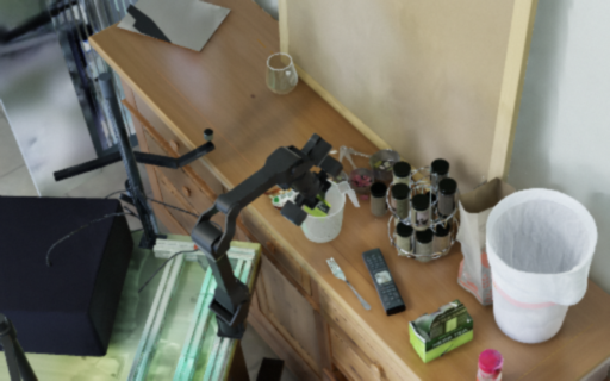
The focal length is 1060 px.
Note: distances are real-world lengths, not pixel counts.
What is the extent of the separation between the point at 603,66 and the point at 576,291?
0.472 m

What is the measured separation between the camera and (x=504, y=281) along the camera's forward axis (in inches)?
89.20

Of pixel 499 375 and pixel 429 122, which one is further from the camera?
pixel 429 122

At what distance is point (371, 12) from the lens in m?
2.617

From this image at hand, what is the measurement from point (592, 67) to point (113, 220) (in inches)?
49.08

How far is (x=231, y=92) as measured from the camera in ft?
10.170

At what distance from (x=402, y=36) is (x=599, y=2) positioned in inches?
22.89

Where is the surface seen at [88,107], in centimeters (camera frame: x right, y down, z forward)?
(-80.5, -30.8, 392.7)

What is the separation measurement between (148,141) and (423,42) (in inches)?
52.00

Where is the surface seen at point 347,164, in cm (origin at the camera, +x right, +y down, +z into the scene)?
(11.5, -7.0, 287.9)

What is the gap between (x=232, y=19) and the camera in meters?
3.312

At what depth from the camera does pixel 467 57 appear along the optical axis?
2.366 metres

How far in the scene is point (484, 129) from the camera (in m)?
2.441

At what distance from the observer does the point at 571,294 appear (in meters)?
2.222

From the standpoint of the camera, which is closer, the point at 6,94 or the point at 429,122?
the point at 429,122

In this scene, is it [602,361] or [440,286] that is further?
[440,286]

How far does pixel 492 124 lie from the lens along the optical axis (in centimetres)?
240.4
